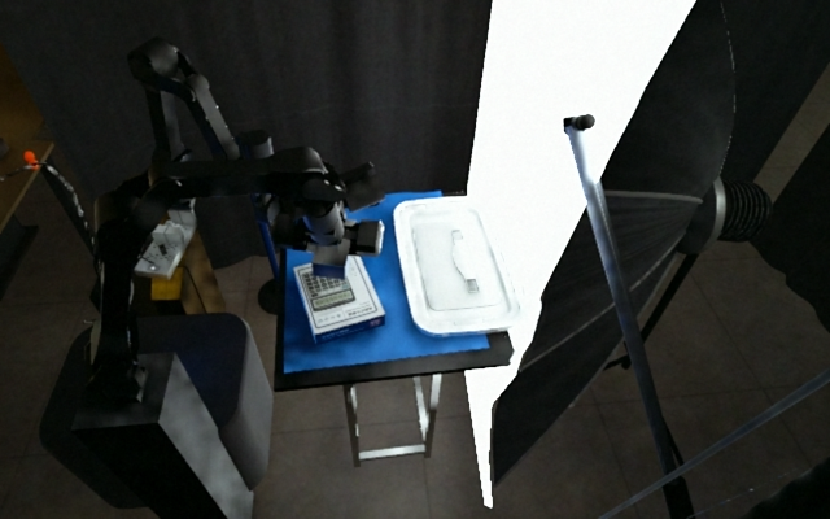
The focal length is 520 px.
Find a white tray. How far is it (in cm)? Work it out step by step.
Pixel: (448, 275)
Edge pixels: (403, 275), (509, 256)
Size in the image = √((509 − 403)² + (275 − 256)²) = 108 px
Physical size ≈ 23.7 cm
Distance = focal length × physical size ÷ size in the image = 520 × 23.7 ÷ 108 = 114.1 cm
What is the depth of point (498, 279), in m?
1.107
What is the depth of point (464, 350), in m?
0.987
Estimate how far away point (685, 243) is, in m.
1.128
